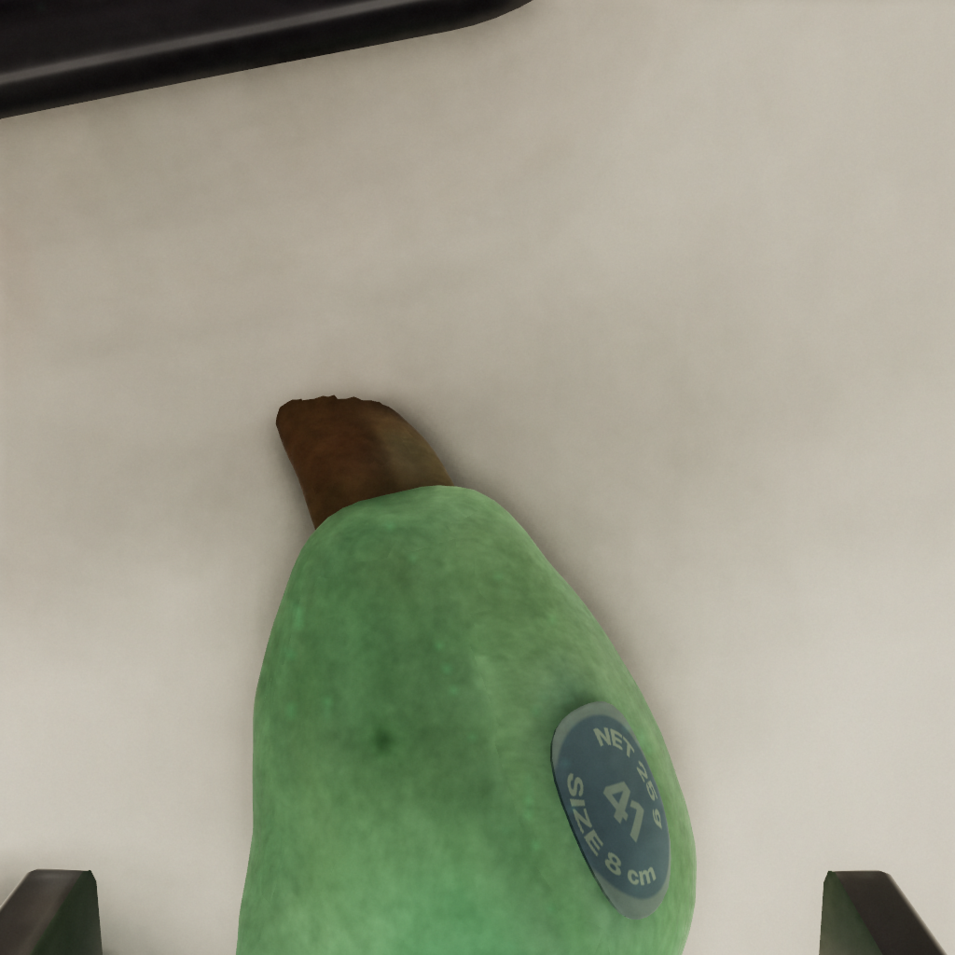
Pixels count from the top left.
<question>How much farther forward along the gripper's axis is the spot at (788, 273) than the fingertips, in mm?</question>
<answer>44</answer>
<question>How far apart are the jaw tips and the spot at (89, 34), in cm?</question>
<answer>11.4</answer>
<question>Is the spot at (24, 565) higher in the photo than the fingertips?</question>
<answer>yes</answer>
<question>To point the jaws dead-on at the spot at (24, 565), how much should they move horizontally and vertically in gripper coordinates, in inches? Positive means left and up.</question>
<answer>2.9, 1.1</answer>
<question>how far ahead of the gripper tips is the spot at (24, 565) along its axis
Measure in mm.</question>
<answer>45</answer>
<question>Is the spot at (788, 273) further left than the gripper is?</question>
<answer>no</answer>
